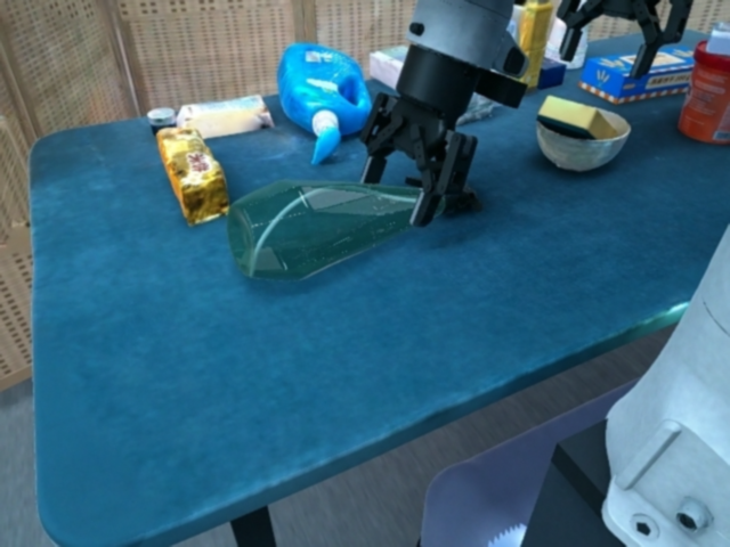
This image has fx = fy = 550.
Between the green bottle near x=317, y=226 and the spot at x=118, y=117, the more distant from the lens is the spot at x=118, y=117.
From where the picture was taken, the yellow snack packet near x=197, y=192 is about sixty-two centimetres away.
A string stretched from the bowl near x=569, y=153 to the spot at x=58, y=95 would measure one hundred five centimetres.
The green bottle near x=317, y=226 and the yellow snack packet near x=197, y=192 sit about twenty centimetres from each other.
